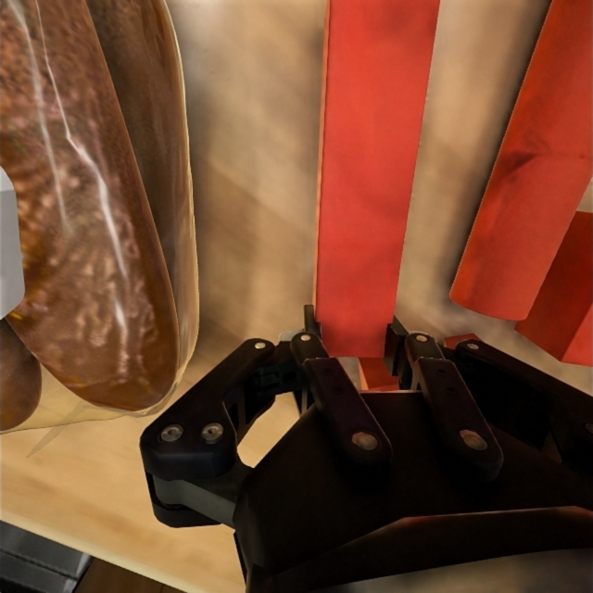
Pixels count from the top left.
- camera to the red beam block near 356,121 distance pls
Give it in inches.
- about 4.4 inches
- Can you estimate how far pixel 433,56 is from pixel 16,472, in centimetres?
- about 39.9 centimetres
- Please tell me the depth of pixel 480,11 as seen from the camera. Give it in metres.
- about 0.132 metres
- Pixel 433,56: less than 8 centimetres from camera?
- no
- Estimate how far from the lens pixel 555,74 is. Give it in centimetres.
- about 11.7 centimetres
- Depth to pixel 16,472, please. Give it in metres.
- about 0.240 metres
